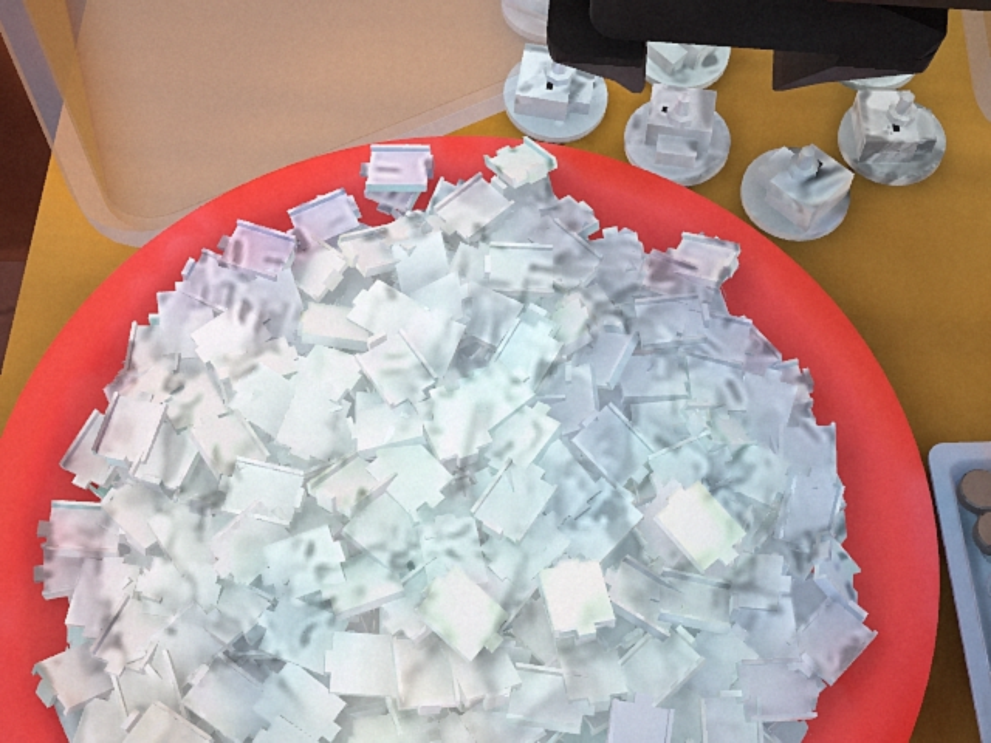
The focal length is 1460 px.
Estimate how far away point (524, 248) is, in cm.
39.2
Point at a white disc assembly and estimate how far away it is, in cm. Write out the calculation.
Pixel: (657, 143)
Edge pixels: (625, 128), (730, 142)
Size in pixels = √((730 - 625)² + (142 - 128)²) = 106 px
Real size ≈ 3.2 cm
Distance from the camera = focal length · real size / size in pixels = 1460 · 3.2 / 106 = 44.1 cm
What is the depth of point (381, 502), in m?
0.351
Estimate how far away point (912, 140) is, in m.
0.434
